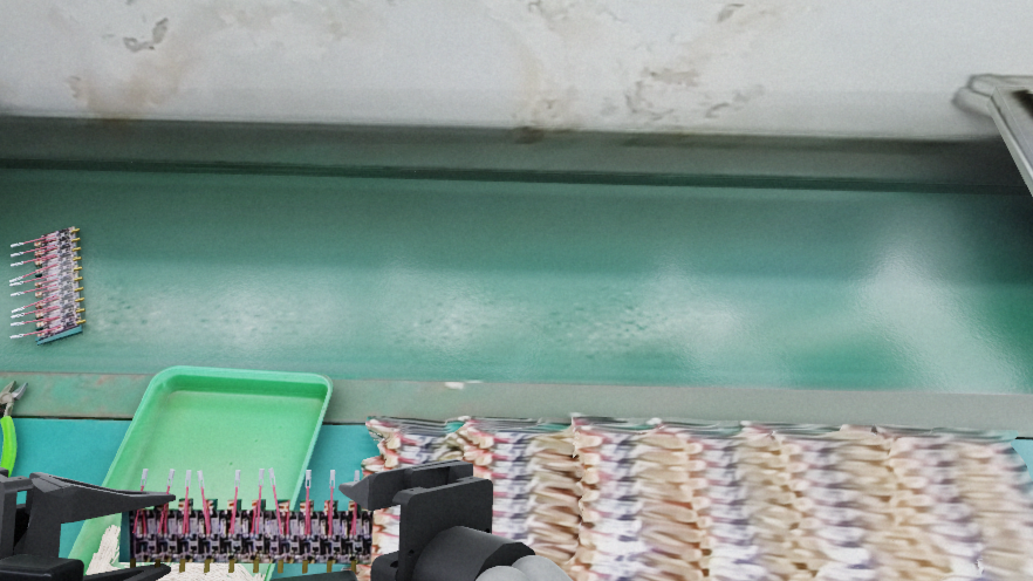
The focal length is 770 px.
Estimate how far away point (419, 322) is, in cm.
80.5
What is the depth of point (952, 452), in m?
0.666
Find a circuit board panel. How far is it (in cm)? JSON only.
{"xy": [354, 533], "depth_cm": 51.0}
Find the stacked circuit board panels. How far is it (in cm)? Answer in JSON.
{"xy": [825, 532], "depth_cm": 61.5}
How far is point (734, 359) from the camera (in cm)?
78.5
